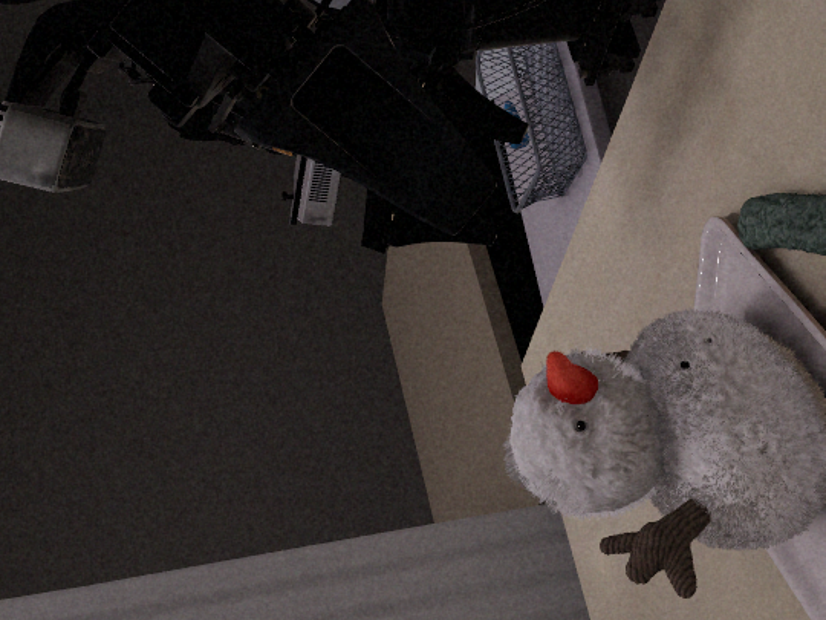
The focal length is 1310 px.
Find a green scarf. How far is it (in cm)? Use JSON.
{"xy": [806, 230], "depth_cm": 76.7}
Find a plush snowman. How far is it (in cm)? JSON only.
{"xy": [742, 455], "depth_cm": 76.1}
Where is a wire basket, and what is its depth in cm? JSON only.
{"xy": [530, 196], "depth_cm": 137.2}
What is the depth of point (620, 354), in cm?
88.5
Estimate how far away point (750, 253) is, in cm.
85.7
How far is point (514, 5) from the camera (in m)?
1.003
